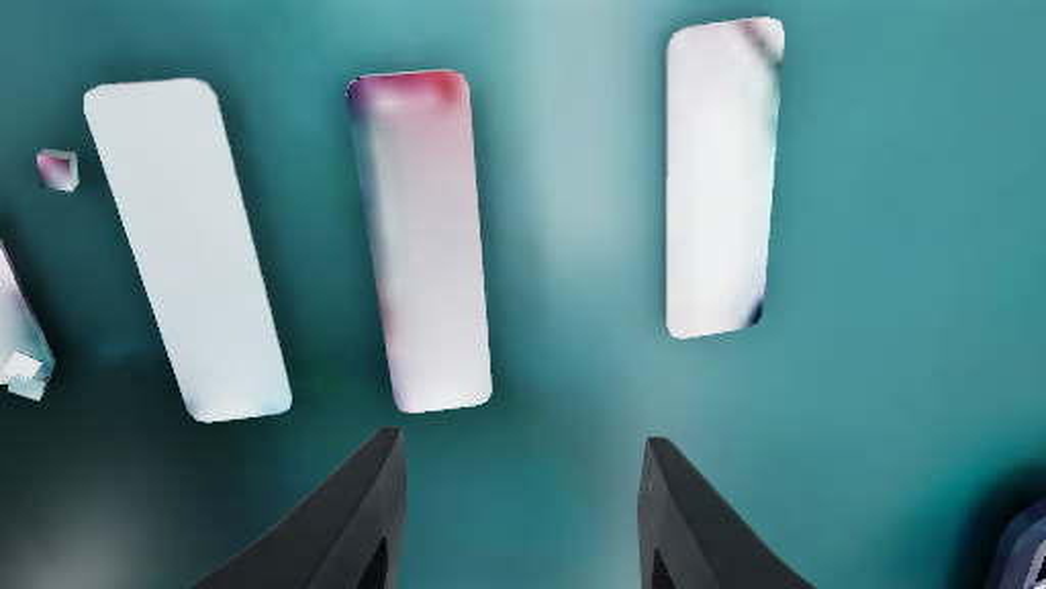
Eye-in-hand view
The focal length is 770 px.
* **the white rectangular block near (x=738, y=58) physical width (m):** 0.02
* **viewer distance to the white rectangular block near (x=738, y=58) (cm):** 12
